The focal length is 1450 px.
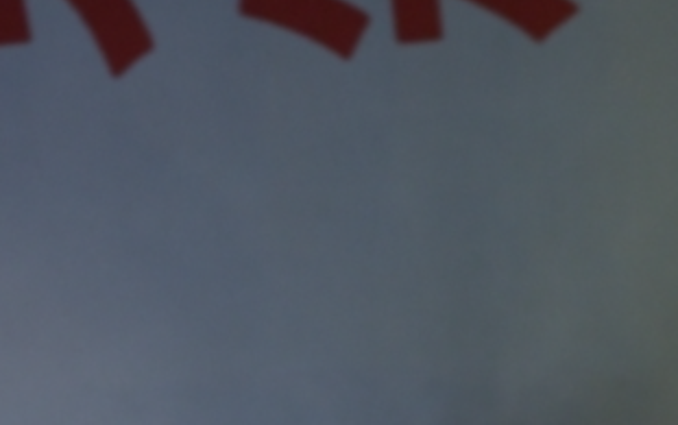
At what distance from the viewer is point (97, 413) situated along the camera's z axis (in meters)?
0.118

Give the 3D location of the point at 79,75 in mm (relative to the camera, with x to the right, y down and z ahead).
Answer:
(-20, -10, 111)

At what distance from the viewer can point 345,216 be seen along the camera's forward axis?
11.2 centimetres

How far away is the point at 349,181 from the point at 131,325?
0.070 feet

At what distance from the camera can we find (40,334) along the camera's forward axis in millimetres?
117

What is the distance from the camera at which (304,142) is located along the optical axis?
110 mm

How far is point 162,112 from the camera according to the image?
0.364 feet

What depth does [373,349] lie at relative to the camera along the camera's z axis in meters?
0.114

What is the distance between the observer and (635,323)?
0.112 metres

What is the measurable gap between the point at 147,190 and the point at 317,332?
1.7 centimetres

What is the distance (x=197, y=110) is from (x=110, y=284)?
1.6 centimetres

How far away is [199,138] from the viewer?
11.1 centimetres

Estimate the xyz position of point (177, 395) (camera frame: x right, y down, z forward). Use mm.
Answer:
(-13, 15, 117)

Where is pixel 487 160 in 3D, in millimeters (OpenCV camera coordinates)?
(11, -4, 109)

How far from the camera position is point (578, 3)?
0.347 ft
